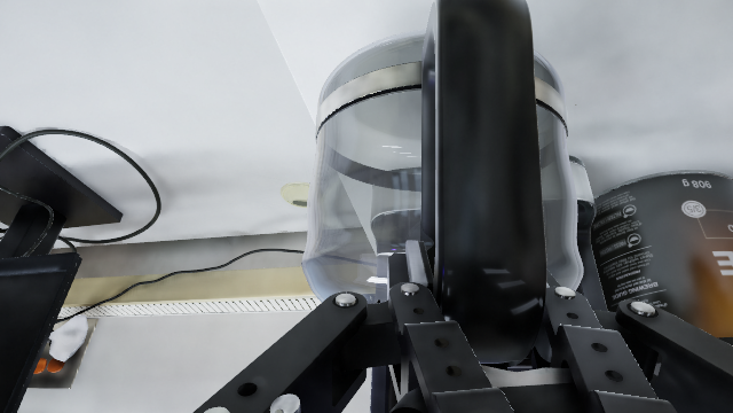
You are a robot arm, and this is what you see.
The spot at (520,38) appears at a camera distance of 13 centimetres.
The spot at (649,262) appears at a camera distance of 37 centimetres.
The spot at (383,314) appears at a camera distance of 12 centimetres.
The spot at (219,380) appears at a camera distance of 71 centimetres.
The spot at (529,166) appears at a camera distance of 12 centimetres.
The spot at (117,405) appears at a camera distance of 73 centimetres.
